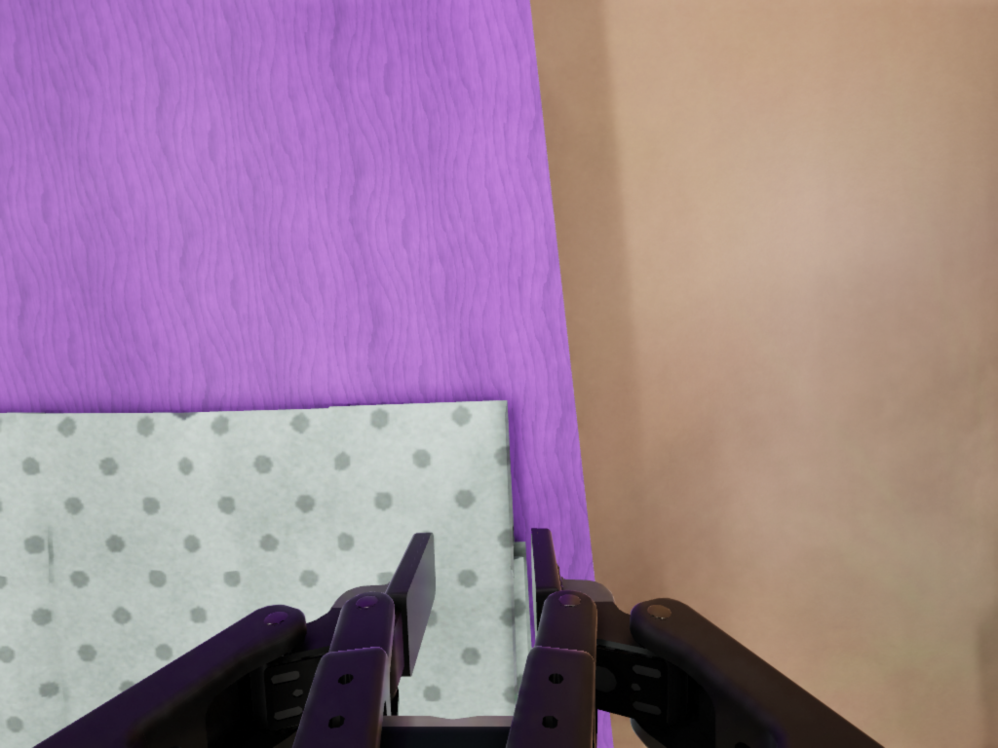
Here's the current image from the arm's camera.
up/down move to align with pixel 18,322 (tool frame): up 0.08 m
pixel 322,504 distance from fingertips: 0.10 m
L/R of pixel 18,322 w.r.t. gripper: left
